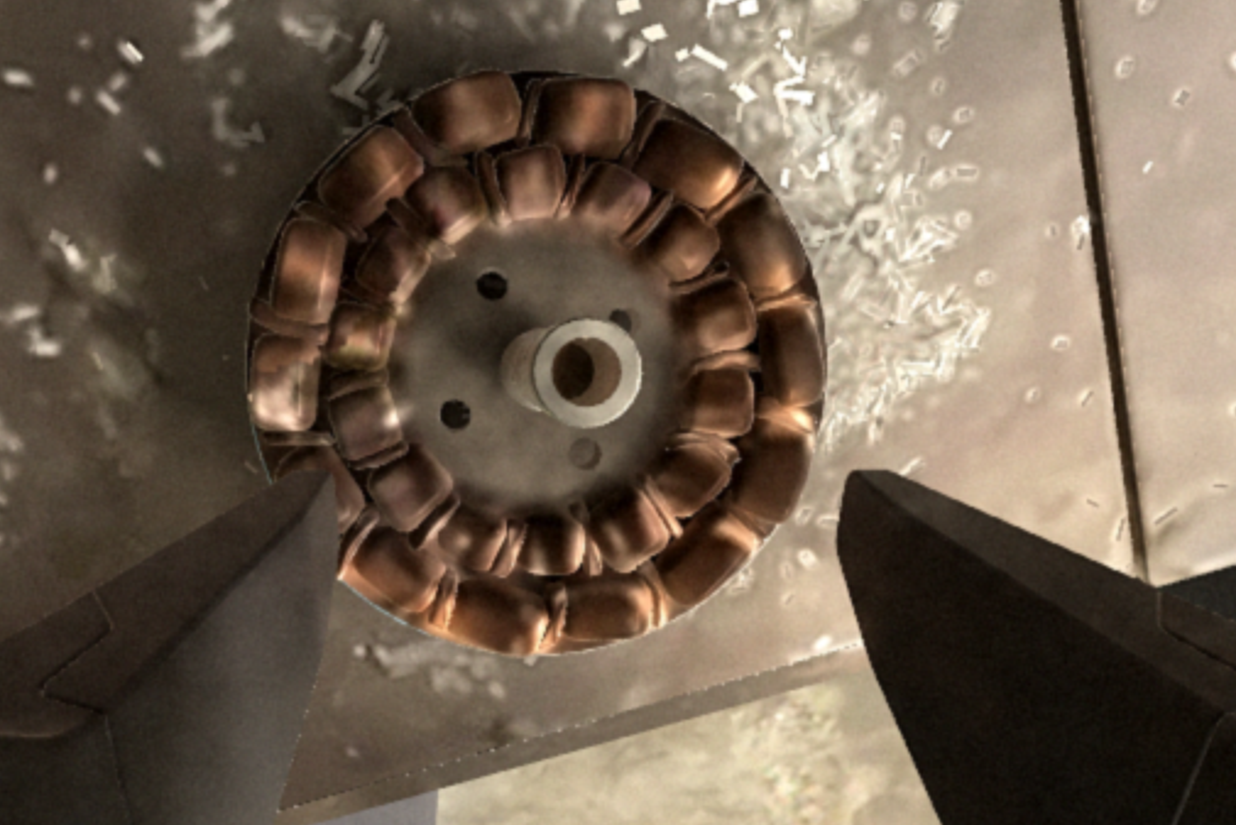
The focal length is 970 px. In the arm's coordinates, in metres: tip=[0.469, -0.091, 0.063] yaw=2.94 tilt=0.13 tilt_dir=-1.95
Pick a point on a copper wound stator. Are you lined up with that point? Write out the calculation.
Copper wound stator: pixel (365, 365)
Going straight down, the gripper lands at: (563, 421)
Error right in the picture ≈ -0.038 m
Error up in the picture ≈ -0.012 m (as if seen from straight overhead; perspective puts the point's pixel above the landing spot)
Picture right, in the arm's axes = (cos(yaw), sin(yaw)) = (cos(2.94), sin(2.94)) = (-0.980, 0.200)
Picture up, in the arm's axes = (-sin(yaw), cos(yaw)) = (-0.200, -0.980)
Move = error right × picture right + error up × picture up = -0.038 × (-0.980, 0.200) + (-0.012) × (-0.200, -0.980) = (0.040, 0.004) m
Target = tip + move = (0.469, -0.091) + (0.040, 0.004) = (0.509, -0.087) m
Distance to move = √(0.040² + 0.004²) = 0.040 m
Lined up (within 0.02 m)? 0.040 ≥ 0.02, so no
